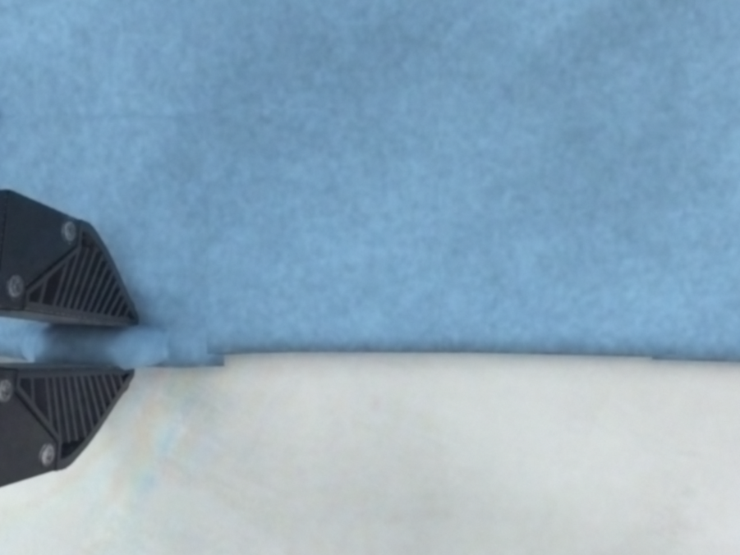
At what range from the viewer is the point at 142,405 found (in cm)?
20.5

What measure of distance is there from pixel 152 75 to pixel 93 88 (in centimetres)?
2.0

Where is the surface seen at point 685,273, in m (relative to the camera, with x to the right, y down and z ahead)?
(0.092, -0.001, 0.190)

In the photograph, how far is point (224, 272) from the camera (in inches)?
7.65

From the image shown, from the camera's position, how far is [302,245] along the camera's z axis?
19.5 cm

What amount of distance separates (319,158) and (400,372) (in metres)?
0.071

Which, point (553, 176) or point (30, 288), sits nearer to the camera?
point (30, 288)

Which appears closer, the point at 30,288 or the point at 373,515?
the point at 30,288

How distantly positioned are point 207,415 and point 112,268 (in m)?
0.061

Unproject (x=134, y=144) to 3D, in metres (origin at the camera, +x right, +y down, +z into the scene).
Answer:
(-0.074, -0.042, 0.195)

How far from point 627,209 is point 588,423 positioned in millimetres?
66

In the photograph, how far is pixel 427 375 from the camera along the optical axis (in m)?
0.200

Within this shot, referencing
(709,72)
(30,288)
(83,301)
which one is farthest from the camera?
(709,72)

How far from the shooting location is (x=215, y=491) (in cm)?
20.5

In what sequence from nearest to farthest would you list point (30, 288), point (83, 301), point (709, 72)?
1. point (30, 288)
2. point (83, 301)
3. point (709, 72)

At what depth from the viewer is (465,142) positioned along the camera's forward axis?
0.191m

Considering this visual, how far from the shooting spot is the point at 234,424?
0.204m

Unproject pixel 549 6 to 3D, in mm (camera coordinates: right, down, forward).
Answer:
(52, -79, 188)

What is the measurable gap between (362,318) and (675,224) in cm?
9.5

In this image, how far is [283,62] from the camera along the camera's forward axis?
0.631 feet

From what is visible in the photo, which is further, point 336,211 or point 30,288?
point 336,211

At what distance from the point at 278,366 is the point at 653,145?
13.0cm

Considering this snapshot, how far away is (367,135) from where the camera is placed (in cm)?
19.2
